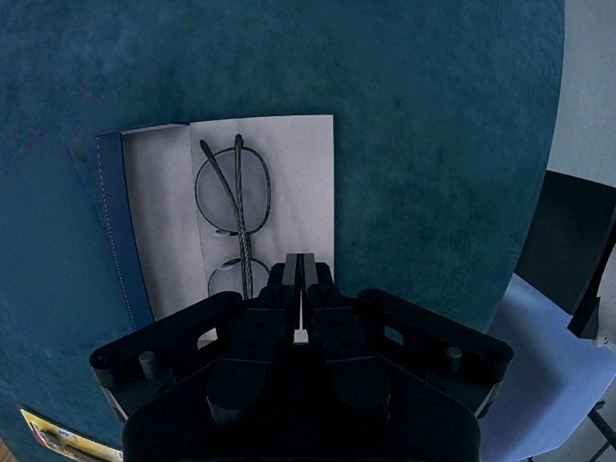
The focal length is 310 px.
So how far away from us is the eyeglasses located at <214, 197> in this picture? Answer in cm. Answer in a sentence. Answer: The z-distance from the camera to the eyeglasses located at <214, 197> is 17.8cm.
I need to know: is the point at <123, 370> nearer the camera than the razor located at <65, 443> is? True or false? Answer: True.
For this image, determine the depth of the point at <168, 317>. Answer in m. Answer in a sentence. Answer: The range from the camera to the point at <168, 317> is 0.094m.
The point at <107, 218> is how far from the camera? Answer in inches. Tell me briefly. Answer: Measured from the camera, the point at <107, 218> is 6.0in away.
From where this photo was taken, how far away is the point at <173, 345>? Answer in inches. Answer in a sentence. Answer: The distance from the camera to the point at <173, 345> is 3.3in.
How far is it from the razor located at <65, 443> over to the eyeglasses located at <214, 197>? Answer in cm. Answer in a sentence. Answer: The segment joining the razor located at <65, 443> and the eyeglasses located at <214, 197> has a length of 40.8cm.
